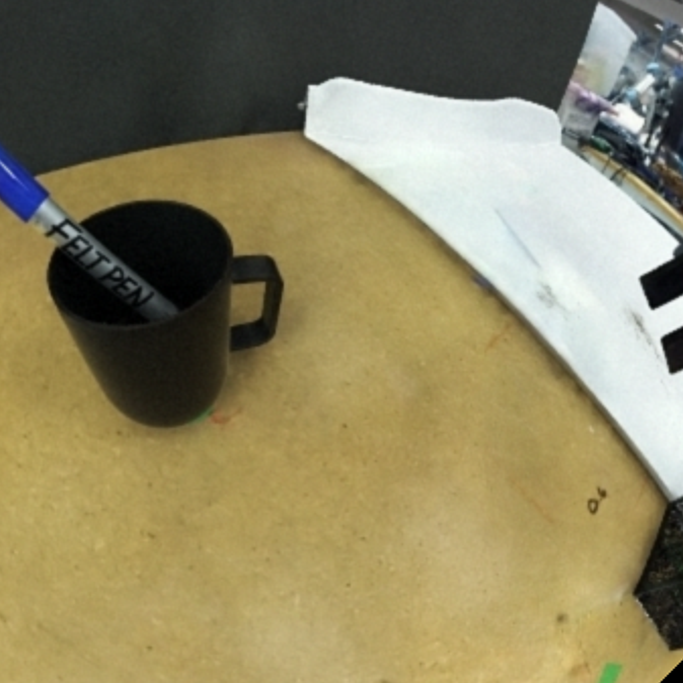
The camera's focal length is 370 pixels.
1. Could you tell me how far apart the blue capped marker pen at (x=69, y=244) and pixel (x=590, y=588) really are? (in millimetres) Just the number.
376
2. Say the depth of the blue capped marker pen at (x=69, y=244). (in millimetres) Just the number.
117
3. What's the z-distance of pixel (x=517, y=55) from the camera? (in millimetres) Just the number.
646
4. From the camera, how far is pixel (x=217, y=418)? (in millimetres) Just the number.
209
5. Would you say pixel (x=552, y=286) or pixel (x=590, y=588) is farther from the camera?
pixel (x=552, y=286)
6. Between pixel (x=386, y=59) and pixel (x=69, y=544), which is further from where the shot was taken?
pixel (x=386, y=59)
